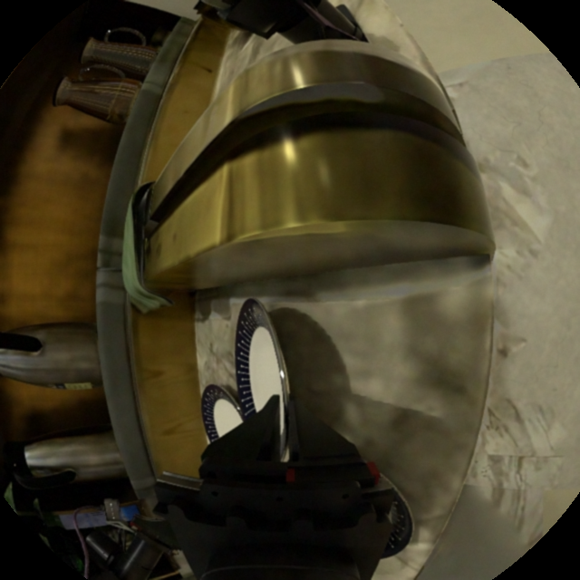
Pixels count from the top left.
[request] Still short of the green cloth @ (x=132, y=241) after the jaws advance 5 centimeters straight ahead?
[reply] yep
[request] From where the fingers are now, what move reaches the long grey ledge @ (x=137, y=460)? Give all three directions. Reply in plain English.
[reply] The displacement from the fingertips to the long grey ledge @ (x=137, y=460) in the end-effector frame is 28.2 centimeters to the left, 22.5 centimeters down and 18.2 centimeters forward.
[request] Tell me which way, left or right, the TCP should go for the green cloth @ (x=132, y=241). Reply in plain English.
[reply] To bring the tool in line with the green cloth @ (x=132, y=241), nudge it left.
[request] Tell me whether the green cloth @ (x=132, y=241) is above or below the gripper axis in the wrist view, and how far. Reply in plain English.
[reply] The up/down move of the end effector in its own frame that lines it up with the green cloth @ (x=132, y=241) is 14.0 centimeters up.
